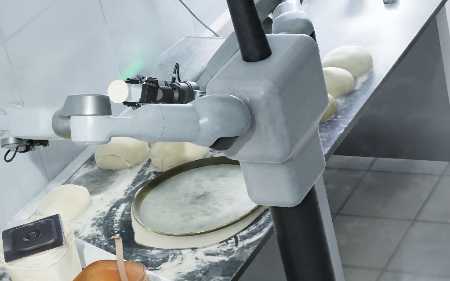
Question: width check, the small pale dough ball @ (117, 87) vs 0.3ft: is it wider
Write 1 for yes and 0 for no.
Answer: 0

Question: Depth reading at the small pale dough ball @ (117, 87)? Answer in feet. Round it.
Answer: 12ft.

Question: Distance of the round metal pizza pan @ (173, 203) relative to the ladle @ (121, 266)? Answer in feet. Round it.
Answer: 2ft.

